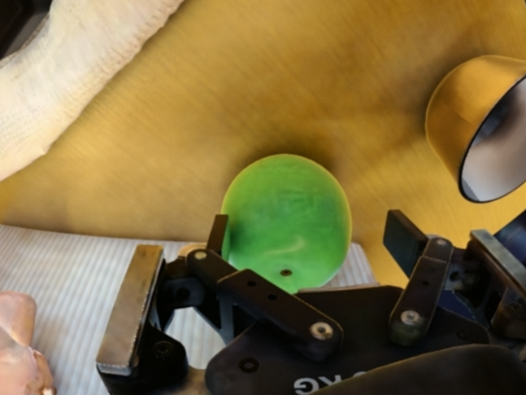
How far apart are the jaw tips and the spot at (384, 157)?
around 73 mm

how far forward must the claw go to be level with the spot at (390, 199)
around 46 mm

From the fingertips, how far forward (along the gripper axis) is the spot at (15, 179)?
around 35 mm

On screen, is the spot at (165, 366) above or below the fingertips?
below

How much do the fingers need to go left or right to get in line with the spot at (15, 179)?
left by 230 mm

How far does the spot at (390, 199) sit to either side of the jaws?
right by 74 mm

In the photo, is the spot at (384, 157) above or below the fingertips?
above

